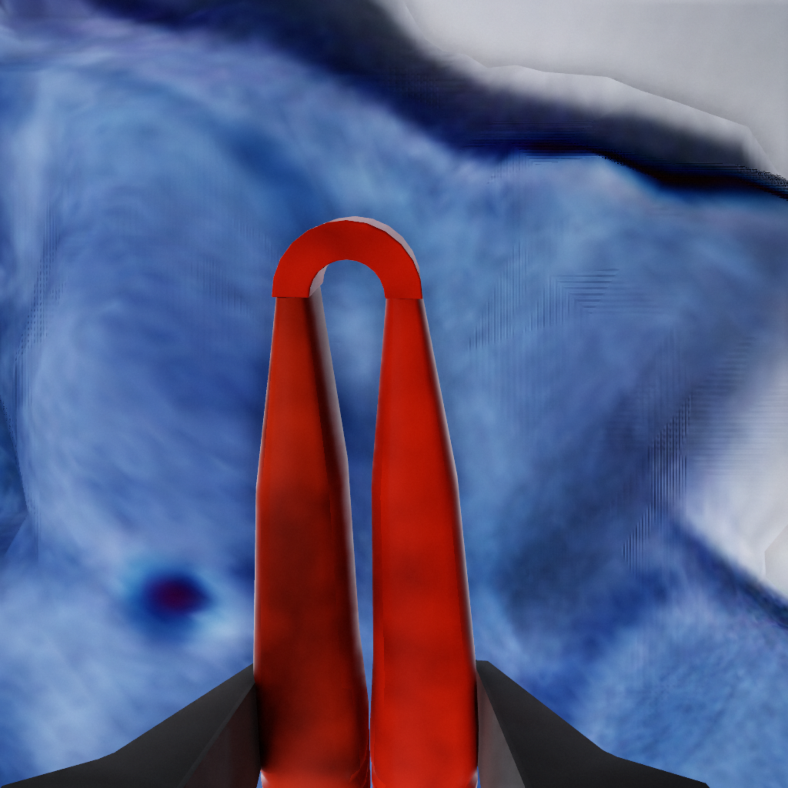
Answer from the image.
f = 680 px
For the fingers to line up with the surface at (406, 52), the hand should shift 0.4 cm right.
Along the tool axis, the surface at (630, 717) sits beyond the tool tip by 3.2 cm.
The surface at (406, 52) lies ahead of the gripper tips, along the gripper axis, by 1.1 cm.
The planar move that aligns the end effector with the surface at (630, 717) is 4.3 cm right and 2.5 cm down.
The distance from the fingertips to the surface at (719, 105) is 9.3 cm.
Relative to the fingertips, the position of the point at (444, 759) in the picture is lower.
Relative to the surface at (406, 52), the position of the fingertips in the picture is lower.
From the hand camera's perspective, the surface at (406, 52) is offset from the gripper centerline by 7.5 cm up.
